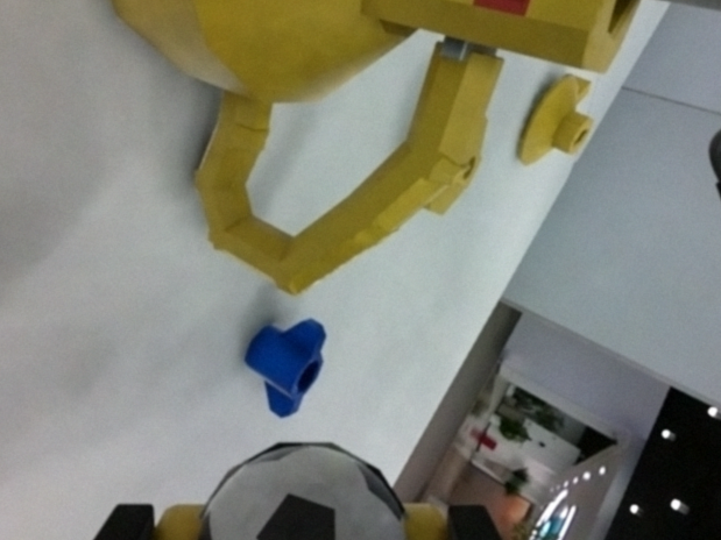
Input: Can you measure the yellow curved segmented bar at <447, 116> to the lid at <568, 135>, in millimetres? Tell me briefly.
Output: Best guess: 344 mm.
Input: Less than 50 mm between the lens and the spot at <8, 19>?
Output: no
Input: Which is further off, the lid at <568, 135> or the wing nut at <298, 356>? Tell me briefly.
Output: My answer is the lid.
